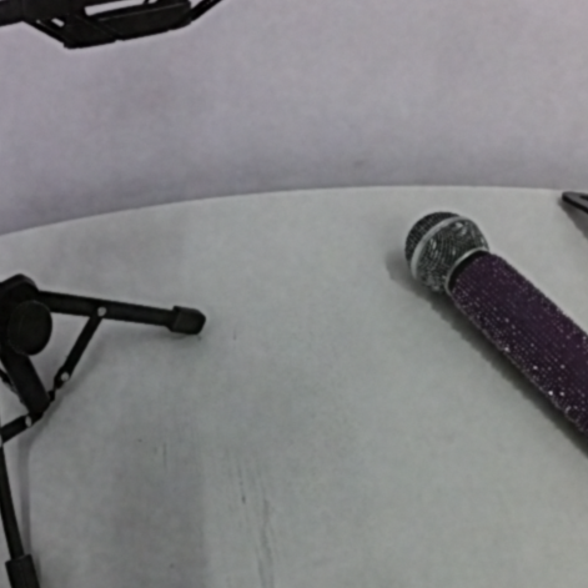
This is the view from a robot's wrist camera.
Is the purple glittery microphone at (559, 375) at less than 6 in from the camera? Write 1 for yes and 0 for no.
0
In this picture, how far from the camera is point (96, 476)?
~8.9 in
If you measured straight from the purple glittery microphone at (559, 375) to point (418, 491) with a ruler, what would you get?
~3.6 in
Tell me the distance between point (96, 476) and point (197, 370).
~3.1 in
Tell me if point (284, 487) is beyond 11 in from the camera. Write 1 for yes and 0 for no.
0
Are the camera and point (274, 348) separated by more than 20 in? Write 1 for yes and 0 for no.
0
